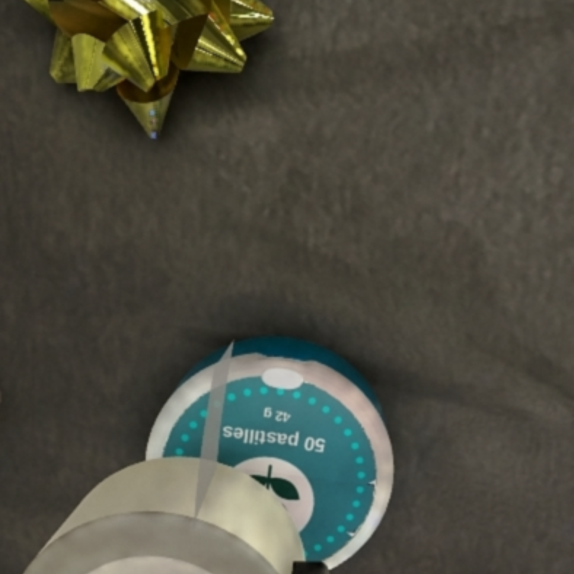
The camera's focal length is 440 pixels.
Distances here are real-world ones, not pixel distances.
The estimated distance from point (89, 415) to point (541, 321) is 16 centimeters.
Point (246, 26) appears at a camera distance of 12 centimeters.
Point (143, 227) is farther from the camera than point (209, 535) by 7 centimeters.
